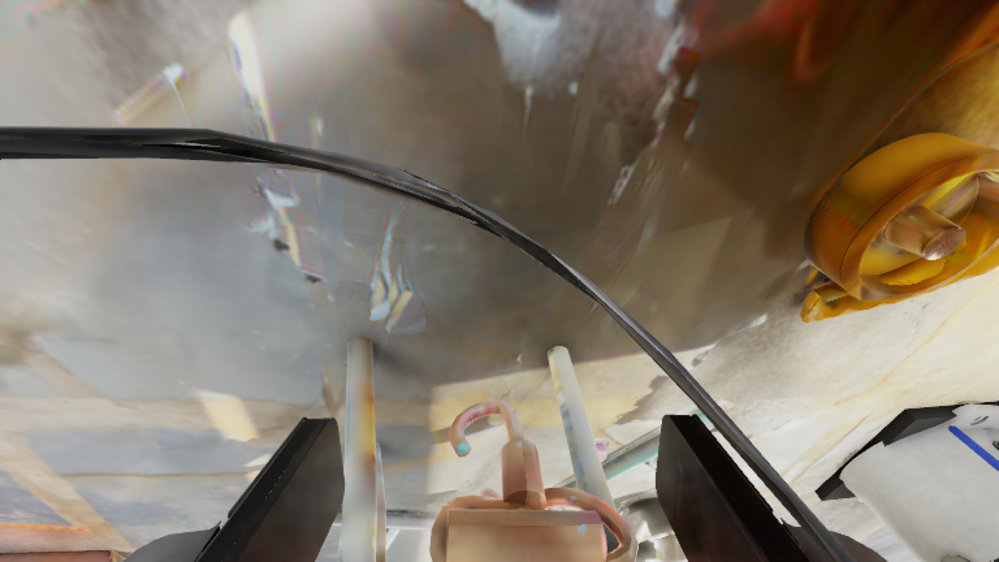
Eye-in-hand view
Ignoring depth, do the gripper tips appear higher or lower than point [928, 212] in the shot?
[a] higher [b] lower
b

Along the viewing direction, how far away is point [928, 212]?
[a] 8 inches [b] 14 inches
a

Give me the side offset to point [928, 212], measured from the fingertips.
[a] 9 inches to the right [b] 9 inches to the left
a

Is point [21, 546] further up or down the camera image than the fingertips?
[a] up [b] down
b

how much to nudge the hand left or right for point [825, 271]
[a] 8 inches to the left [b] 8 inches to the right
b

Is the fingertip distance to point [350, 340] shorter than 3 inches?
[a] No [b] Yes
a

